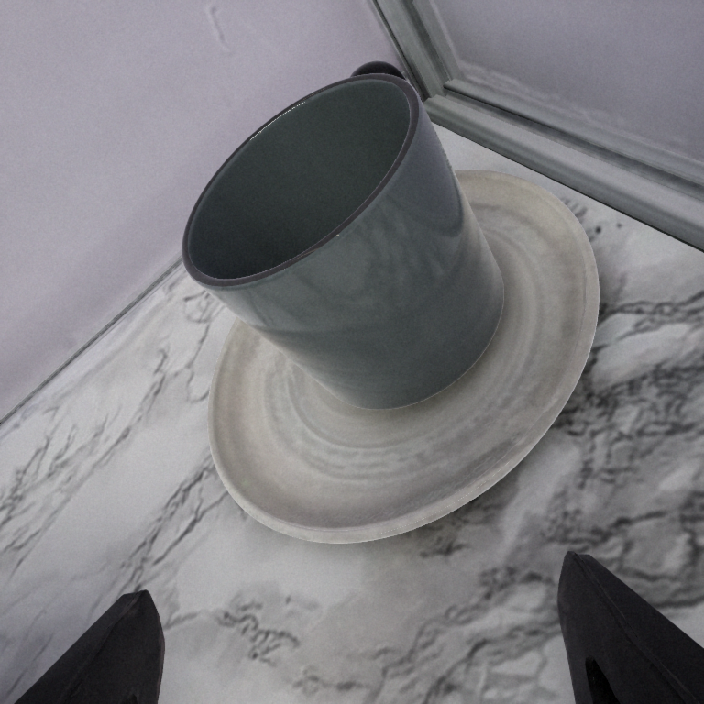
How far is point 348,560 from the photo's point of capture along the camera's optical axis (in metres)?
0.210

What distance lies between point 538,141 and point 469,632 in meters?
0.283

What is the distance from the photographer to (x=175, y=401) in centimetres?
32.6

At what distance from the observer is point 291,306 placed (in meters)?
0.171

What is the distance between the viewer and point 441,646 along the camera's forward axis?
0.177 m

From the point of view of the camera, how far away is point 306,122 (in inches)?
8.71

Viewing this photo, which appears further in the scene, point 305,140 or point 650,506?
point 305,140

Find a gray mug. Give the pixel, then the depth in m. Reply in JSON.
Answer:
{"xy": [393, 221], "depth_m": 0.161}

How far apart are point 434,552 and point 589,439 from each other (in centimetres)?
6.5

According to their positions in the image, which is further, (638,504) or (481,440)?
(481,440)

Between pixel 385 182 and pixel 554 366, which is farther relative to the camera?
pixel 554 366

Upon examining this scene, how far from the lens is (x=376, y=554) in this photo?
0.206 m

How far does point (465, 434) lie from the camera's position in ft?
0.669

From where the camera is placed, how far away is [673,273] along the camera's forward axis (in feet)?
0.670

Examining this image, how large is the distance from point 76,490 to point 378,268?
0.845 feet

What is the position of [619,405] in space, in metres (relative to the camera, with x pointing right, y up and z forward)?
(0.089, -0.018, 0.188)

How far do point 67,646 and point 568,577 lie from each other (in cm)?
26.2

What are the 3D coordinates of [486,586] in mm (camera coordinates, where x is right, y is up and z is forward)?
(43, -74, 179)
